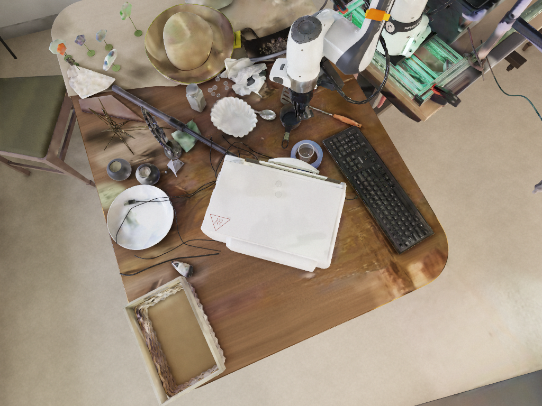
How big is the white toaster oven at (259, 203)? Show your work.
Real size: about 35.0 cm
Opposite edges: (212, 191), (338, 224)
Size in the image = sqrt((338 - 212)^2 + (224 - 191)^2) = 130 px
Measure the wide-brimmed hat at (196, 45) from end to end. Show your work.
Real size: about 31.9 cm
Opposite edges: (146, 33), (231, 54)
Size in the image = sqrt((231 - 146)^2 + (54 - 33)^2) = 88 px
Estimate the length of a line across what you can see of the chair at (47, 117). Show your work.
Real size: about 50.8 cm
Opposite edges: (47, 75), (47, 171)
Size in the image = 171 - 75 = 96 px
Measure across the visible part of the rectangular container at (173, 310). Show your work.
Real size: about 28.5 cm
Opposite edges: (151, 291), (195, 387)
Size in the image = sqrt((195 - 151)^2 + (387 - 291)^2) = 106 px
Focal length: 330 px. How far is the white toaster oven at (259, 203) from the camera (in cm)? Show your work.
Depth = focal length * real size / size in the image = 330 * 35.0 / 130 = 88.8 cm
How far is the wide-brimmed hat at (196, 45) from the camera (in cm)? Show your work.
Depth = focal length * real size / size in the image = 330 * 31.9 / 88 = 119.6 cm
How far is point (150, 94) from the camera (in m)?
1.222
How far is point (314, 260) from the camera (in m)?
0.862
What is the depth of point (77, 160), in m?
2.015
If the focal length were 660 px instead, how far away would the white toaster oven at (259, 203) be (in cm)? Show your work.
Depth = focal length * real size / size in the image = 660 * 35.0 / 130 = 177.7 cm
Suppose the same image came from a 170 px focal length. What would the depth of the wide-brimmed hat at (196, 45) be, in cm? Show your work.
Depth = focal length * real size / size in the image = 170 * 31.9 / 88 = 61.6 cm
